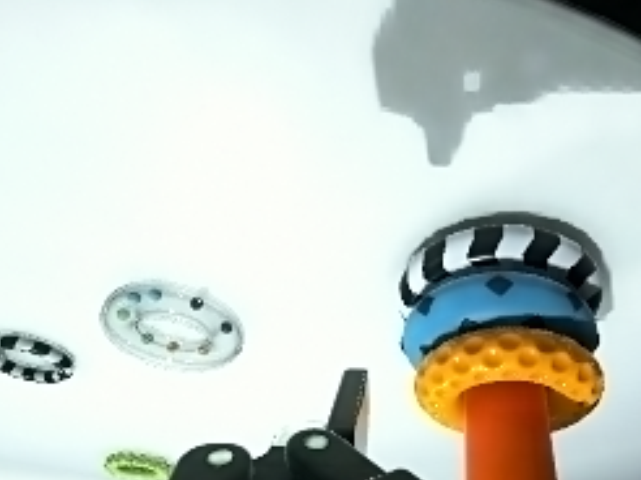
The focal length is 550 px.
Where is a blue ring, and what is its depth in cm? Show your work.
Location: (467, 296)
Edges: (404, 325), (591, 308)
Span in the image = √((591 - 404)² + (325 - 308)²) = 188 px
True span ≈ 8.7 cm
Distance = focal length · true span / span in the image = 550 · 8.7 / 188 = 25.5 cm
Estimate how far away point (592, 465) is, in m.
0.53
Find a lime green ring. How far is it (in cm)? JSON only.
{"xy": [110, 460], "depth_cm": 56.2}
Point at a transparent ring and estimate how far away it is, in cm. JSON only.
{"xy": [157, 301], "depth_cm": 30.2}
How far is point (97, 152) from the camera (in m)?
0.24
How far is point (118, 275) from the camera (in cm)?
31.5
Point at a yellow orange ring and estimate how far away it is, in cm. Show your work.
Location: (561, 361)
Edges: (414, 379), (603, 379)
Span in the image = 603 - 414 = 189 px
True span ≈ 8.4 cm
Distance = focal length · true span / span in the image = 550 · 8.4 / 189 = 24.4 cm
